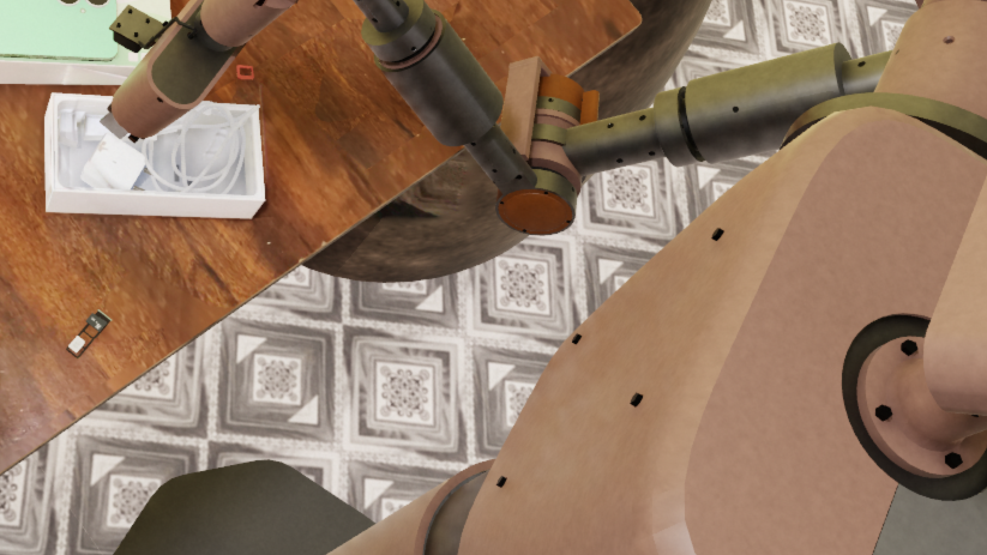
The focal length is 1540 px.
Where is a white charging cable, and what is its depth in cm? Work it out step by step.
Pixel: (209, 109)
Endpoints: (142, 144), (244, 149)
Size in pixels = √((244 − 142)² + (149 − 144)²) = 102 px
Real size ≈ 9.4 cm
Depth = focal length × real size / size in pixels = 1540 × 9.4 / 102 = 141.9 cm
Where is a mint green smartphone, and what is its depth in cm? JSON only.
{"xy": [34, 26], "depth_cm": 132.4}
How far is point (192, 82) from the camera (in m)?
1.106
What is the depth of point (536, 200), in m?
1.195
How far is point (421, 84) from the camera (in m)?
1.091
